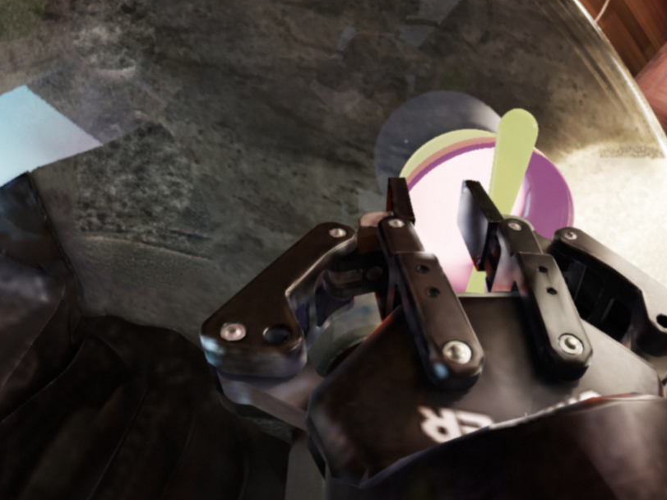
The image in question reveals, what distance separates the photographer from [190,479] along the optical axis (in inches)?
14.90

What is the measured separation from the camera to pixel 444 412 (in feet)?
0.23

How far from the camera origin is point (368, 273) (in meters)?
0.13

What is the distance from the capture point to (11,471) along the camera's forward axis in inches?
9.71

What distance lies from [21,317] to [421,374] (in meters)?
0.36

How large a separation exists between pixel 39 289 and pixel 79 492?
0.703 ft

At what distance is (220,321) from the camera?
8.8 cm

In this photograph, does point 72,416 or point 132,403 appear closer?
point 72,416

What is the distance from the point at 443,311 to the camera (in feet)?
0.28

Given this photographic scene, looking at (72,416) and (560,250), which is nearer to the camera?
(560,250)

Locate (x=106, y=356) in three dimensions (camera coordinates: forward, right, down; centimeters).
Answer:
(37.3, -23.7, 11.3)

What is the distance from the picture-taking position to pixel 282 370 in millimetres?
84

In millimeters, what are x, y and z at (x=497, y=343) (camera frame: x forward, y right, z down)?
(84, 36, 21)

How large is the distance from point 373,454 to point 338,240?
0.07 metres

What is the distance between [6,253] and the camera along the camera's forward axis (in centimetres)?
31.3

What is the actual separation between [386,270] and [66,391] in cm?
36.7
